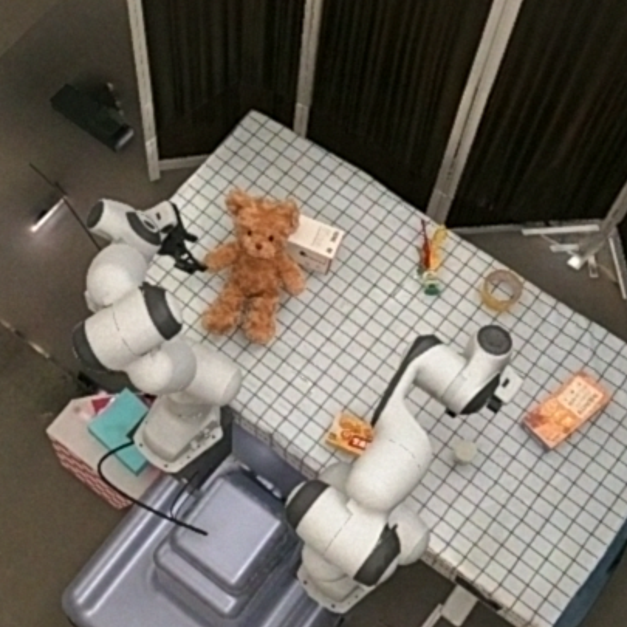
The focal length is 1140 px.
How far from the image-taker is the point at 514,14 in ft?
8.910

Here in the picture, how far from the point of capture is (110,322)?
2099mm

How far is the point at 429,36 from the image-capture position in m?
2.973

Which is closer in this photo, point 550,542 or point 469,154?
point 550,542

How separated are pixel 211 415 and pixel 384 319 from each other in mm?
525

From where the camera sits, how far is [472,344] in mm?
2204

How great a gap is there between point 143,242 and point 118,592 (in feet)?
3.290

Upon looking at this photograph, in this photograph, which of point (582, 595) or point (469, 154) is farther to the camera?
point (469, 154)

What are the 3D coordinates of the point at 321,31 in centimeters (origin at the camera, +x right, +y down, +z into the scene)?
(2.2, -80.8, 326.7)

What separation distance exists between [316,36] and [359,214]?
61.6 cm

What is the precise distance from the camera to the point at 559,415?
2.770 meters

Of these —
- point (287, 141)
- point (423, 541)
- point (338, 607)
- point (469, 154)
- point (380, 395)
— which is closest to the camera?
point (423, 541)

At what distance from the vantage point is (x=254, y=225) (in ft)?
9.038

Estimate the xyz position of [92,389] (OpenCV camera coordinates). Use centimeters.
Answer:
(-68.5, 23.6, 350.2)

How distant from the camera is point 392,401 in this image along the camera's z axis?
2113 mm

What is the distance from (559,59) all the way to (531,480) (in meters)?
1.053

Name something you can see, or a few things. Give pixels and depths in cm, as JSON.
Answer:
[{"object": "teddy bear", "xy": [263, 231], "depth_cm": 275.4}, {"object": "long black box", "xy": [82, 106], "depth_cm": 389.8}]

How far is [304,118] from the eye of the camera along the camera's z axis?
3.675m
